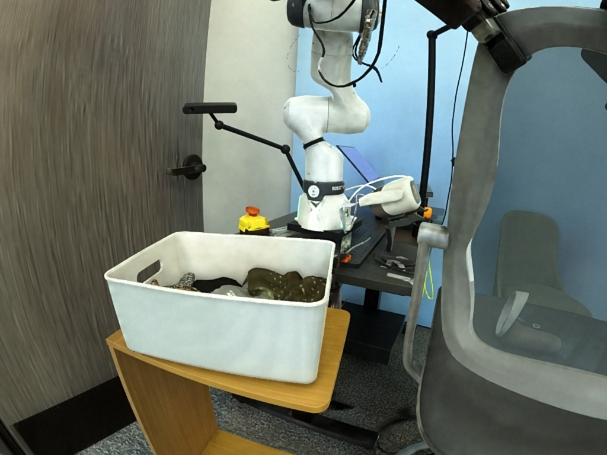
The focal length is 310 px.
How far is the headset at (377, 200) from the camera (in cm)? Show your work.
Actual size: about 7.4 cm
Edges: (374, 190), (383, 217)
Apparent size = sqrt((383 - 374)^2 + (217 - 190)^2) = 28 px
Depth = focal length * actual size / apparent size = 310 * 7.4 / 28 = 81.9 cm
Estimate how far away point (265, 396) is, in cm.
43.4
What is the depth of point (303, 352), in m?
0.436
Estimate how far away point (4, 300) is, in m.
0.554
